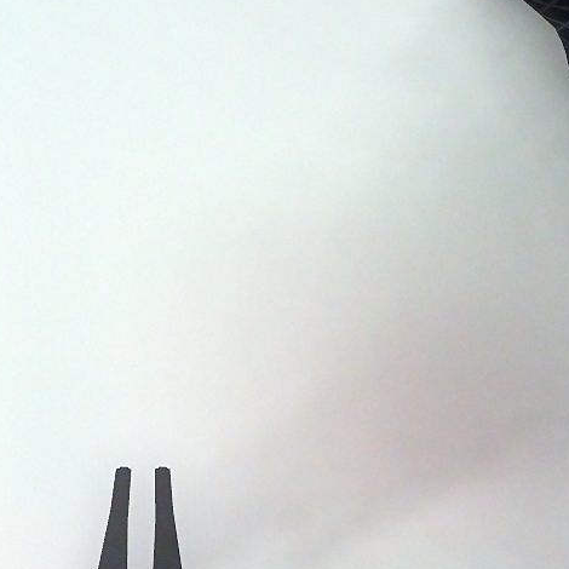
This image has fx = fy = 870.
1. Could you estimate how far the point at <173, 562> is from the camera in inches? Leave out the unit.
5.8
2. Tell me if the point at <109, 562> is nearer to the camera than 2.5 in.
No.
3. The point at <170, 503> — depth in inches? Leave out the unit.
5.8
4. Could you check if the point at <164, 528> is closer to the camera than 3 in?
No.
5. Let me check the distance from the point at <162, 533> to the point at <157, 494>. Give it in inches. Leave out the unit.
0.3
6. Quick one: depth of the point at <165, 557> in inches? Leave out the unit.
5.8
7. Is the point at <162, 533> less than 4.6 in out from the lens?
No.
